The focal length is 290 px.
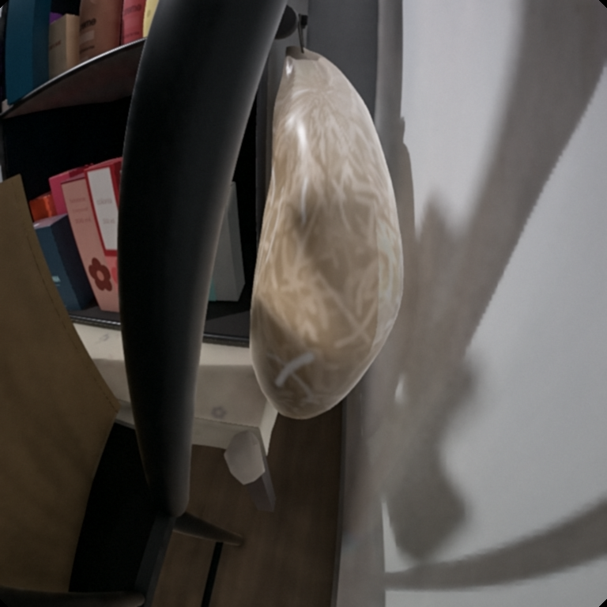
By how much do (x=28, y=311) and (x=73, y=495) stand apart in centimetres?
15.0

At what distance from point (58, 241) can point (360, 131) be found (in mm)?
401

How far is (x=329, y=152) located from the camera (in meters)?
0.180

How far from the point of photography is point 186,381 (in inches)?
3.99

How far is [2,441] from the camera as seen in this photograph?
94 millimetres

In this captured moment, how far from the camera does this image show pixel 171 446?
11.7cm

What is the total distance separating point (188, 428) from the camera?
12.5 cm

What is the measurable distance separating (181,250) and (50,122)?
0.549 metres

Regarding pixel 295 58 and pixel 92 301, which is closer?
pixel 295 58

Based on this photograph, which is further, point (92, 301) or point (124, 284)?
point (92, 301)

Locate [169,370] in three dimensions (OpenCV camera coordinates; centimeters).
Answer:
(-4.5, 2.3, 9.0)

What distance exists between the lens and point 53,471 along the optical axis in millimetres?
133

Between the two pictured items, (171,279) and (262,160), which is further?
(262,160)

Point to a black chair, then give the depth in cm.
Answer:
(190, 93), 4.5 cm

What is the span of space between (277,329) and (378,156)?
0.148 meters

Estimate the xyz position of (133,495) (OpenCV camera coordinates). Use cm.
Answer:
(-14.2, 16.0, 17.7)

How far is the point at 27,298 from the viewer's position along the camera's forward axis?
0.135 m

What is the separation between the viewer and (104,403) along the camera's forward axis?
22.3cm
